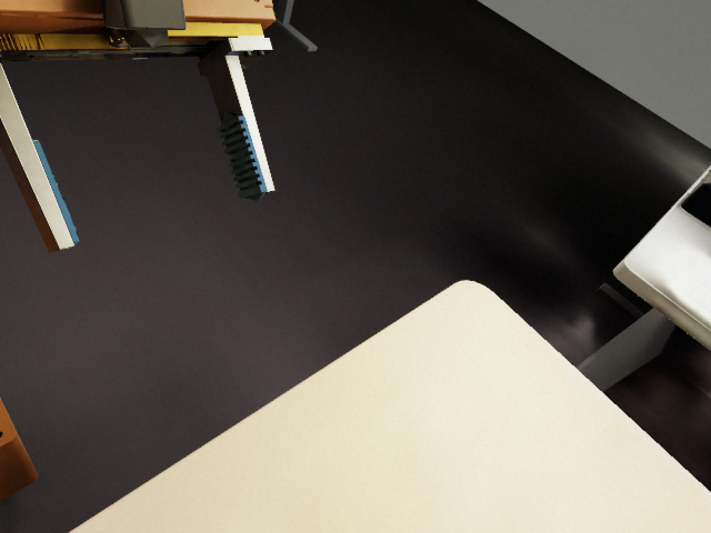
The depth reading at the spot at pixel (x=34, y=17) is 16.8 centimetres.
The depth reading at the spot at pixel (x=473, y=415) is 46.0 centimetres.
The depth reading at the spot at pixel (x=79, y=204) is 140.9 centimetres.
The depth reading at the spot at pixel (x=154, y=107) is 186.9 centimetres.
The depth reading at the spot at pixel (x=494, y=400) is 48.2 centimetres.
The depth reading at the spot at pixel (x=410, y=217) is 193.3 centimetres.
